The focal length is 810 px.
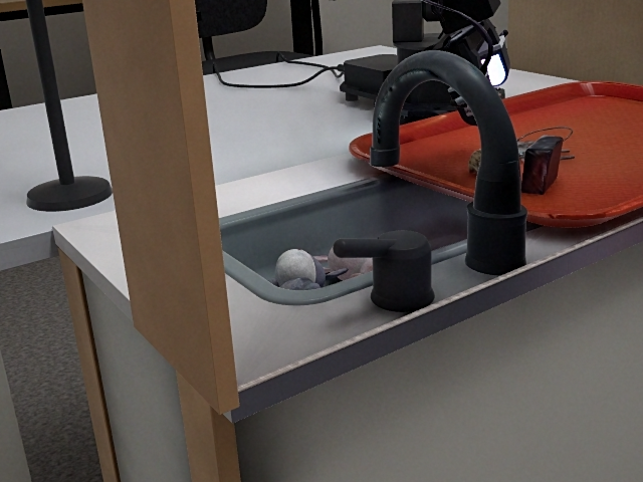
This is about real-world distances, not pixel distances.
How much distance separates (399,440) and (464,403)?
0.204 ft

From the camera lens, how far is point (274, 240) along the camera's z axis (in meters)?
0.70

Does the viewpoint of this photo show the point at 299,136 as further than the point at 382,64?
No

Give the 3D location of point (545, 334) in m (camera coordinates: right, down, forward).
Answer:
(0.175, 0.074, 0.638)

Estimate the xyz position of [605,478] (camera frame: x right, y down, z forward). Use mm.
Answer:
(263, 220, 755)

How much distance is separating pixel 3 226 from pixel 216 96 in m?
0.49

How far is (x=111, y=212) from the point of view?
719 millimetres

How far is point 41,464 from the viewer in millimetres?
1586

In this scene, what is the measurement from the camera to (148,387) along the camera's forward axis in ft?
1.92

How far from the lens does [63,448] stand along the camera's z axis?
1630 millimetres

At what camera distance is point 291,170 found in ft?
2.63

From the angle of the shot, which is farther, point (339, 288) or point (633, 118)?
point (633, 118)

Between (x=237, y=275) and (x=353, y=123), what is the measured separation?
442 millimetres

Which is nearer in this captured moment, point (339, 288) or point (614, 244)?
point (339, 288)

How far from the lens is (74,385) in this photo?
6.058 ft

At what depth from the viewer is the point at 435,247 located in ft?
2.49

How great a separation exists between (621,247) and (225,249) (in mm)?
313

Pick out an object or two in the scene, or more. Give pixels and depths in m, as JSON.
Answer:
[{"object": "tap handle", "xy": [399, 258], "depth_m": 0.504}, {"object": "black box-shaped pouch", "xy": [550, 156], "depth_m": 0.668}]
